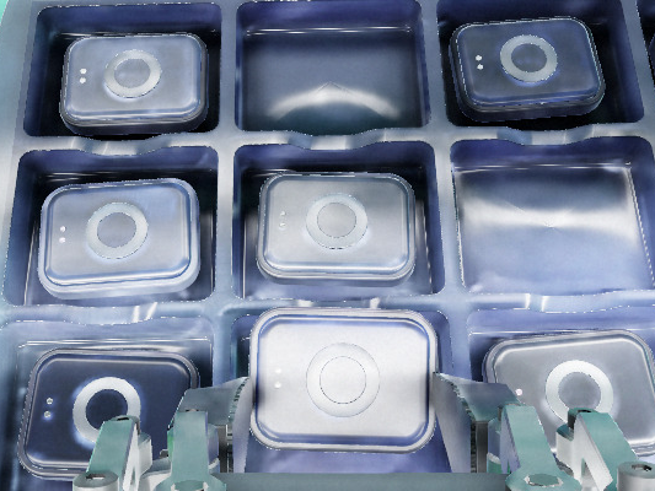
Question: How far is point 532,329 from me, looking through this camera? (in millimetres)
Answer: Roughly 280mm from the viewpoint.

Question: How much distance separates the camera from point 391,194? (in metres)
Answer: Roughly 0.286m.

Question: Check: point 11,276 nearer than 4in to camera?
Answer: no

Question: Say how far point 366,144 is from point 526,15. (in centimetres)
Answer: Best guess: 8.6cm.

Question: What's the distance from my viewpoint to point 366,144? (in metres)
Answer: It's about 0.294m away.

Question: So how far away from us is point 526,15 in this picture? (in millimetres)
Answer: The depth is 326mm.

